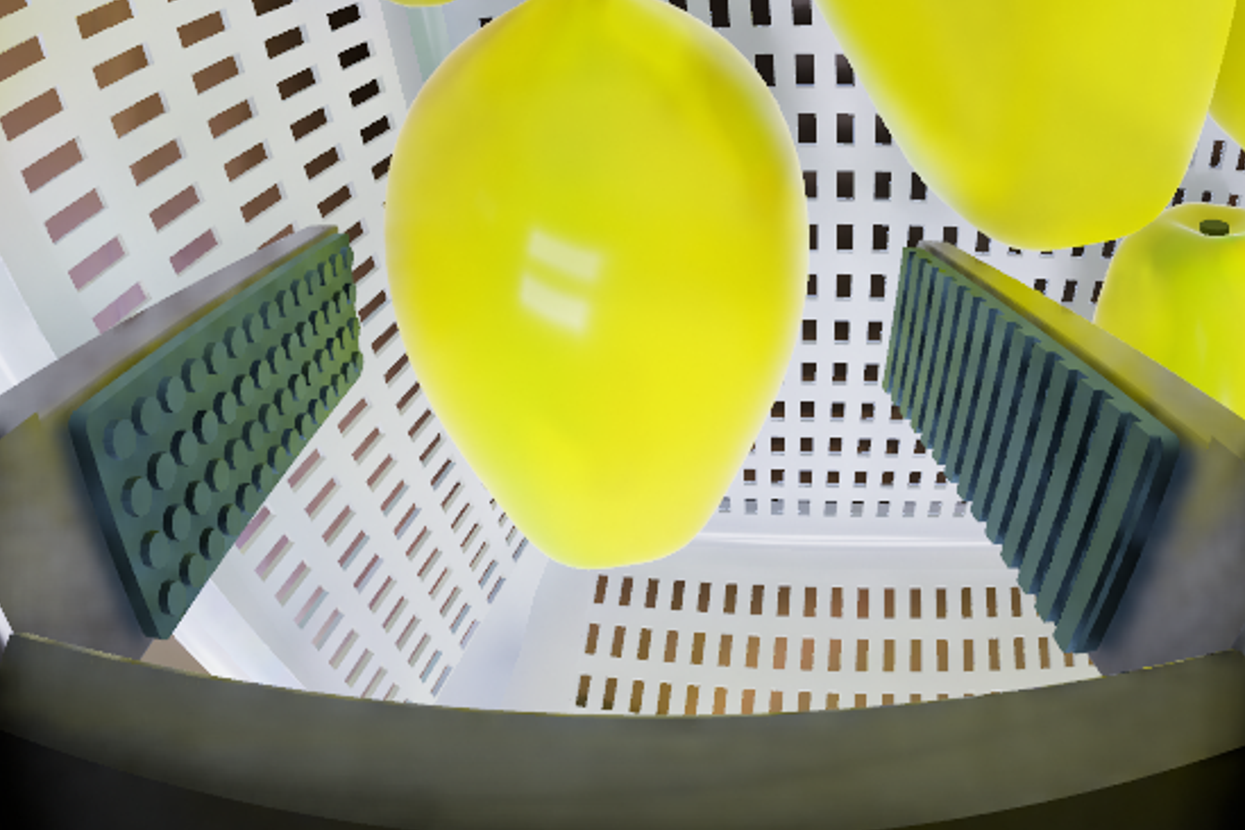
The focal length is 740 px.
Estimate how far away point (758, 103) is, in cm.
9.2
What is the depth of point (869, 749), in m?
0.022
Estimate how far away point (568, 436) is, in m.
0.100
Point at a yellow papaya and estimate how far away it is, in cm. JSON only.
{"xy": [670, 275], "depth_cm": 8.7}
